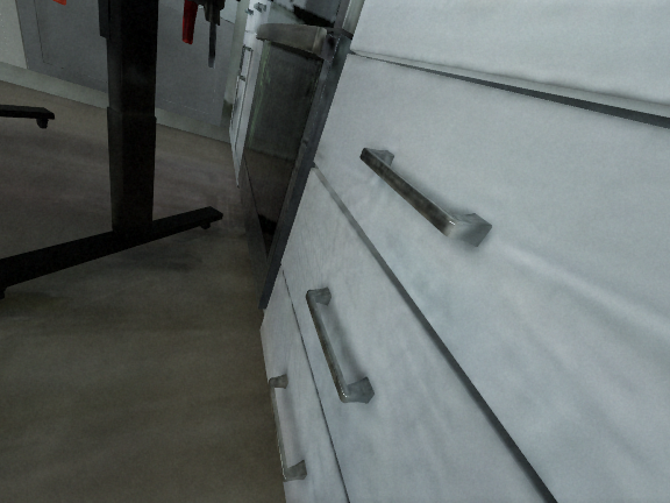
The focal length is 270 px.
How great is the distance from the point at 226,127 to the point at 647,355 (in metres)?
2.245

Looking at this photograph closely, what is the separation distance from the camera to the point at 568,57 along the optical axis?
0.452ft

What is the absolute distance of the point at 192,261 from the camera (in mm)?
950

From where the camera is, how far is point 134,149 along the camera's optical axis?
2.279 feet

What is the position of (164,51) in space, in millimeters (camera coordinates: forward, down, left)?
(1628, -1143, 966)

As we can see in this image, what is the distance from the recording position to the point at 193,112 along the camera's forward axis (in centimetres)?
183.6

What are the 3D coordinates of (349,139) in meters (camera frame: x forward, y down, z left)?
(0.349, -0.143, -0.021)

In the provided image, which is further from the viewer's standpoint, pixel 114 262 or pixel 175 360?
pixel 114 262

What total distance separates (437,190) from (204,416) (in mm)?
651

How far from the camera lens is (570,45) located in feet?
0.451

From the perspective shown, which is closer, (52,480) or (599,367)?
(599,367)

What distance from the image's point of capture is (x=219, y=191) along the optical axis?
1.417m

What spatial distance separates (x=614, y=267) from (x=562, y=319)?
0.033 metres

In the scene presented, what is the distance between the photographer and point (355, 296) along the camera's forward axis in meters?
0.302

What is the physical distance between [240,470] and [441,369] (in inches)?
21.39

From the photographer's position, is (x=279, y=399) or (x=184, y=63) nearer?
(x=279, y=399)

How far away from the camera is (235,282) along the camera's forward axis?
0.937m
